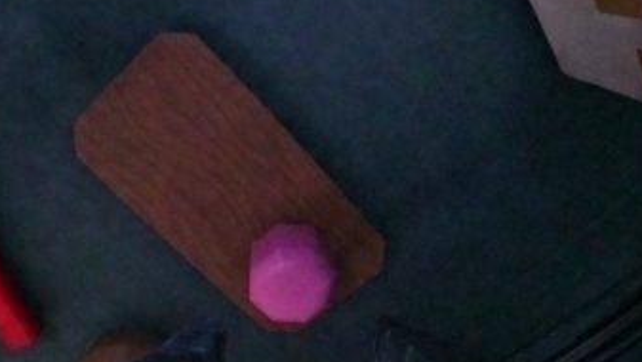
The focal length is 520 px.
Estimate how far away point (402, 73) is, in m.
0.156
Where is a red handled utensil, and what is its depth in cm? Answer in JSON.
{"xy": [21, 315], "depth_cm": 18.4}
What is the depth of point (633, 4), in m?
0.095
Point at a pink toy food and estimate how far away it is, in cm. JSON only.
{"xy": [305, 261], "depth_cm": 15.4}
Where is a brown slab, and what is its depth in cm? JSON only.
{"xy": [227, 193], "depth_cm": 16.8}
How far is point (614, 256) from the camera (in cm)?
19.1
